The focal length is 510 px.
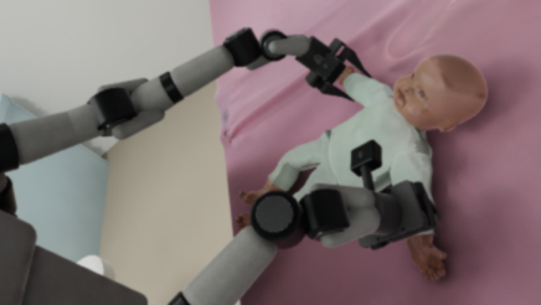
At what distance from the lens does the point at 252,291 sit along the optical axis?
96.6 cm

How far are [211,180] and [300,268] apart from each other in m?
1.761

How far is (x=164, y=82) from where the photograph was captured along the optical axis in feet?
3.178

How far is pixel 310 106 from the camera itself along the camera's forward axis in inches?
45.10

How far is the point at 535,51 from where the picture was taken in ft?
2.740

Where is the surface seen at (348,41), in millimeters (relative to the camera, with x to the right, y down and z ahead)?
(172, -249, 1154)

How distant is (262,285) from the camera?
95.7 cm

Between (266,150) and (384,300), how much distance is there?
48.5 centimetres

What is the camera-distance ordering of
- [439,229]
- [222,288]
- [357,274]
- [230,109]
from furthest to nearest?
[230,109]
[357,274]
[439,229]
[222,288]

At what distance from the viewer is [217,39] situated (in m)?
1.670

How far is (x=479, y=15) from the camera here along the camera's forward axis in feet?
3.125

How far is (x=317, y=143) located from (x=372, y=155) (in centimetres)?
26.1

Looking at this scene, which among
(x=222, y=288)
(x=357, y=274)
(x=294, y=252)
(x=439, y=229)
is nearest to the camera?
(x=222, y=288)

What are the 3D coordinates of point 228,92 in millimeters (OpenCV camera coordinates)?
(-116, -168, 1409)

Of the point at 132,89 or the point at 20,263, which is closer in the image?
the point at 20,263

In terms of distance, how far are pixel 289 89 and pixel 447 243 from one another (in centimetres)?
57.3

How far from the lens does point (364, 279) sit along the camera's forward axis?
82.1 cm

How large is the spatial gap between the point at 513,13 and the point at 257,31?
76.2 cm

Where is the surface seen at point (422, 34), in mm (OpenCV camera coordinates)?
(298, -234, 1027)

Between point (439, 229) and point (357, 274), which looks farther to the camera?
point (357, 274)

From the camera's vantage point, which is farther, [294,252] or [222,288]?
[294,252]

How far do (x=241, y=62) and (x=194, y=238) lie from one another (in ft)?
5.401

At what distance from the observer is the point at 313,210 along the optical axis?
647 mm
